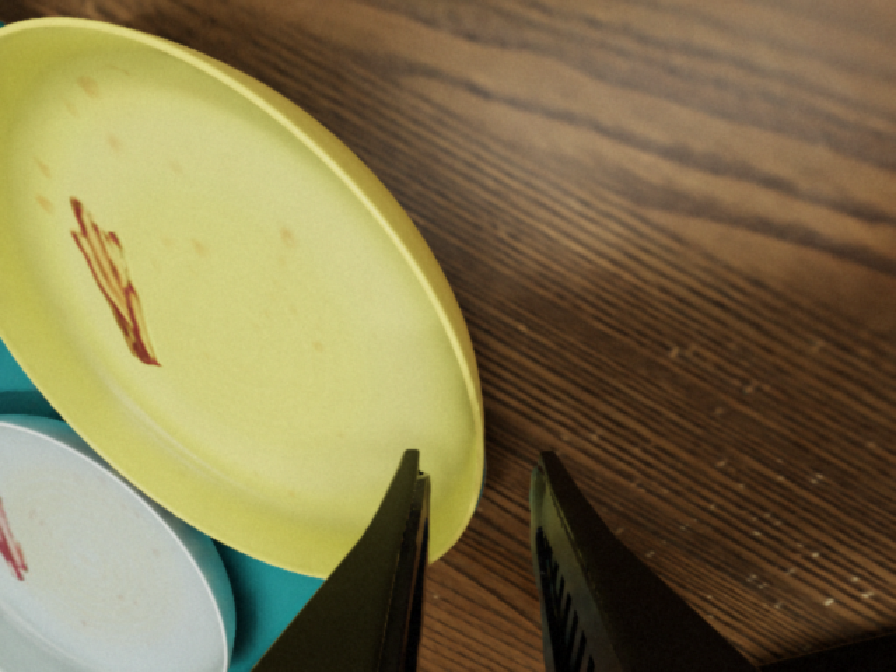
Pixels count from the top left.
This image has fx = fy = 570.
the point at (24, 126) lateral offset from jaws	left 12.9 cm
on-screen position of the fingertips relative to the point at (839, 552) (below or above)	above
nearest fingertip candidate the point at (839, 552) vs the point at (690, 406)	the point at (690, 406)
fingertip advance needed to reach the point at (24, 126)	8.0 cm
